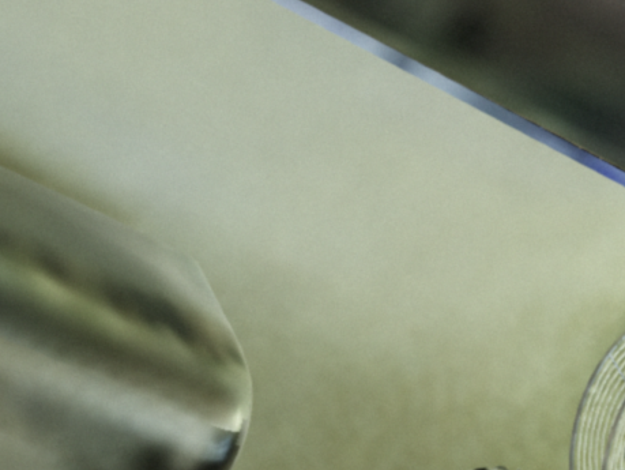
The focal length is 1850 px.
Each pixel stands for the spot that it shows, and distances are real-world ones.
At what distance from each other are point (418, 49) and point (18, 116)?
1.452ft

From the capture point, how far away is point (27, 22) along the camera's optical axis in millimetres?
724

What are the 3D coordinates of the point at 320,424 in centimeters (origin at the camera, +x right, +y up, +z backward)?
(0.4, -8.8, -85.3)

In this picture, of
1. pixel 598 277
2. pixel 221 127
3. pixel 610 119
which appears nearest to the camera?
pixel 610 119

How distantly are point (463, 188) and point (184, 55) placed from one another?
5.53 inches

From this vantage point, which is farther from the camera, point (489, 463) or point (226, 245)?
point (489, 463)

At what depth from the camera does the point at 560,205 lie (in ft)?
2.679

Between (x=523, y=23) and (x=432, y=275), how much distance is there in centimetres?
50.5

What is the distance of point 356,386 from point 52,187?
17.5 centimetres

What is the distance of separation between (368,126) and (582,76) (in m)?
0.449

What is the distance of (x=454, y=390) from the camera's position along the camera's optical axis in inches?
33.78

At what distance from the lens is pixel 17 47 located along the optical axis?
72.9cm

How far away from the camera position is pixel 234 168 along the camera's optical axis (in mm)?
775

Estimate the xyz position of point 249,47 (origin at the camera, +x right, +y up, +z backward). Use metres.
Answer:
(-0.025, 0.076, -0.748)

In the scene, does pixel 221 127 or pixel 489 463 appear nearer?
pixel 221 127

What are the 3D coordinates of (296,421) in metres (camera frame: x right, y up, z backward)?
(-0.008, -0.086, -0.849)

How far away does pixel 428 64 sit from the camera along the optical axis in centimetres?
32.6

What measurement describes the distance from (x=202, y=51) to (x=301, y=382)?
173 mm

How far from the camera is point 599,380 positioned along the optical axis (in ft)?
2.862

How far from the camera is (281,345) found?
82.6 cm

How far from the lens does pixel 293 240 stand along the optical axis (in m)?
0.799

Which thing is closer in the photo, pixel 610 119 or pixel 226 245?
pixel 610 119

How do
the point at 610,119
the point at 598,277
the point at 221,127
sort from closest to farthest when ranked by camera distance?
the point at 610,119, the point at 221,127, the point at 598,277
